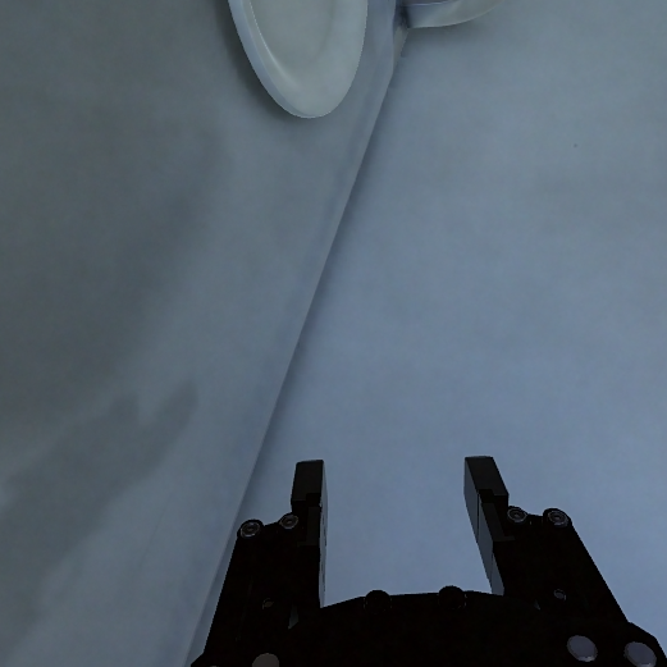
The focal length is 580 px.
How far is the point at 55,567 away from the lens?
0.937 feet

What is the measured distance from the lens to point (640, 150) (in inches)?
19.28

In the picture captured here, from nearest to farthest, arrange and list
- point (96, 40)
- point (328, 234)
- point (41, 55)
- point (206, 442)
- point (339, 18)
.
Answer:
point (41, 55) < point (96, 40) < point (206, 442) < point (339, 18) < point (328, 234)

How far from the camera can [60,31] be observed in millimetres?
243

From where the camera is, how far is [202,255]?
35.4cm

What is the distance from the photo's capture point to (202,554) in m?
0.40

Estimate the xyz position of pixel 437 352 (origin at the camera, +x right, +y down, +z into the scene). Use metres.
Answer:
(0.084, 0.015, 0.468)

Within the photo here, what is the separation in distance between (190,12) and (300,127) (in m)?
0.14

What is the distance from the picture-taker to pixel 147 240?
30.9 centimetres

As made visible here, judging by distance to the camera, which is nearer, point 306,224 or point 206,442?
point 206,442

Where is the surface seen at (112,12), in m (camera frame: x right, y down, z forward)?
(-0.101, -0.147, 0.265)

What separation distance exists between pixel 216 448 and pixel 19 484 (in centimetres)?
15.2

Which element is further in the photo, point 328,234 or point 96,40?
point 328,234

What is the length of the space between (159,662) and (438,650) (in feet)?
1.07

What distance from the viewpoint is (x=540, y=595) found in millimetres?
128

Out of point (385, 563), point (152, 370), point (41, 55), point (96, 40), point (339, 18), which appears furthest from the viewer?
point (339, 18)

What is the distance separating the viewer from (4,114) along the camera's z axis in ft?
0.74

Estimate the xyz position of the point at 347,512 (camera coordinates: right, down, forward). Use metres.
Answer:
(0.011, 0.133, 0.437)

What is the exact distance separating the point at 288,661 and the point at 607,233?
0.45m

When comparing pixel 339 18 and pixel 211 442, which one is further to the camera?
pixel 339 18

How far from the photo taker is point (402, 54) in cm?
62.4

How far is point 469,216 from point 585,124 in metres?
0.14

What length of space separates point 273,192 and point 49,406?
0.22 meters
